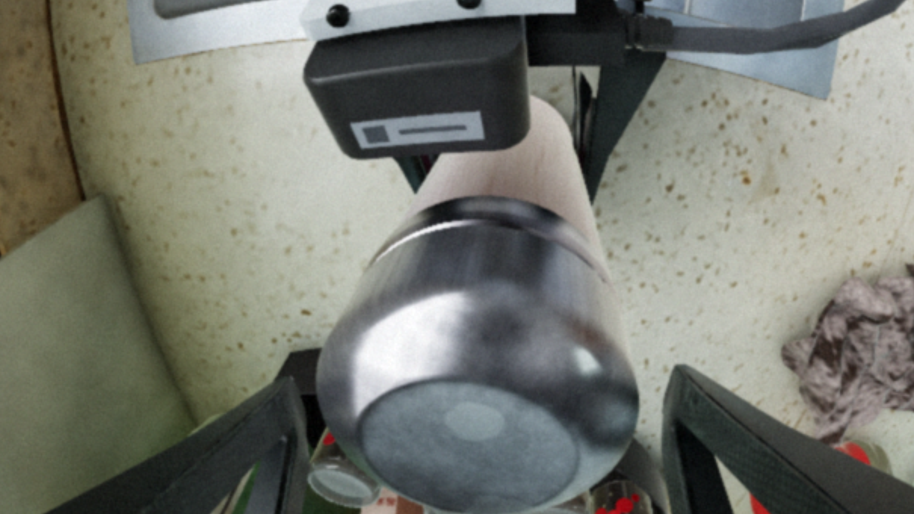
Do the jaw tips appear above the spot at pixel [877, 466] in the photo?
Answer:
Yes.
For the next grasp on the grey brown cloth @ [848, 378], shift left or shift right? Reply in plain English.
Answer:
To grasp the grey brown cloth @ [848, 378], the jaws have to slide right.
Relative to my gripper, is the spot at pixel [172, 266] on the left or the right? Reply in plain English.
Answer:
The side of the gripper that the spot at pixel [172, 266] is on is the left.
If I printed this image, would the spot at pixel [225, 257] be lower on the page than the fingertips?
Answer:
No.
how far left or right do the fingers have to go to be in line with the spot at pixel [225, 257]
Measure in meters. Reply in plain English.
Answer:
Laterally, the spot at pixel [225, 257] lies away from the gripper tips by 0.169 m to the left.
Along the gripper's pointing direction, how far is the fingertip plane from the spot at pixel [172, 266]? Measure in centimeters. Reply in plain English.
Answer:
Moving straight along its axis, the tool tip reaches the level of the spot at pixel [172, 266] after 19.6 cm.
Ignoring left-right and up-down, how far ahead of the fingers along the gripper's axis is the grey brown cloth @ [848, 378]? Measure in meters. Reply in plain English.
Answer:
The grey brown cloth @ [848, 378] lies ahead of the gripper tips, along the gripper axis, by 0.120 m.
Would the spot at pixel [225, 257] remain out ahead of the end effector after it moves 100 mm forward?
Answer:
Yes
